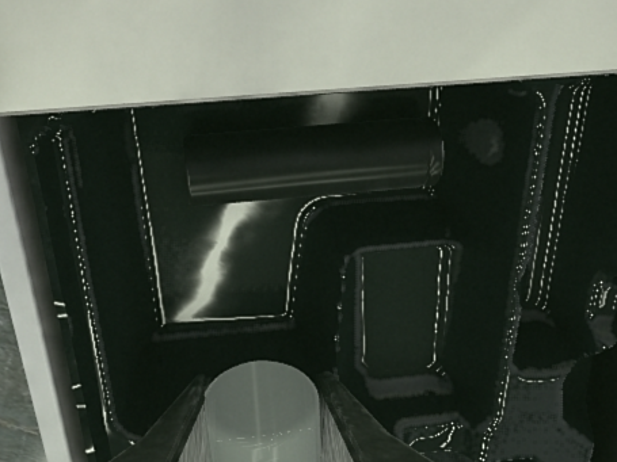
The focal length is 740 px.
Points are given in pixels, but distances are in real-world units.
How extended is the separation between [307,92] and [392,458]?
0.075 metres

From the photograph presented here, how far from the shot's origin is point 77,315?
0.167 m

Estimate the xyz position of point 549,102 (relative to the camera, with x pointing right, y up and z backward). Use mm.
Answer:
(52, 28, -164)

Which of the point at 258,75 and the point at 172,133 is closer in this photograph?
the point at 258,75

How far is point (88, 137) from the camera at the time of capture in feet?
0.537

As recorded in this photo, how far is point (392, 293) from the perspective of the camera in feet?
0.682

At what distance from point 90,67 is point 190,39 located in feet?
0.061

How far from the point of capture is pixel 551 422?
21.3 centimetres

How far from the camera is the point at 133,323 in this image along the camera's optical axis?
0.671 ft

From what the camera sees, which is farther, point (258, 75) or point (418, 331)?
point (418, 331)

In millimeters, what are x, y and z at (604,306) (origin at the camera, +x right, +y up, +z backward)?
(80, -21, -204)

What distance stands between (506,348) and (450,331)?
21 mm

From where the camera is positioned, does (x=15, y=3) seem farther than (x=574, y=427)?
No

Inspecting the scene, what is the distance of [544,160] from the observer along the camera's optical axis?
0.171 metres

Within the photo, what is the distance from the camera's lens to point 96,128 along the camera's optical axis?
17.1 centimetres

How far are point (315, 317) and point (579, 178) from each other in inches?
3.17

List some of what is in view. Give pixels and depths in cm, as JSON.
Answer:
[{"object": "small translucent bottle", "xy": [243, 445], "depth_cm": 11.6}]

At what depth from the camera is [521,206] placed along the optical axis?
178 millimetres
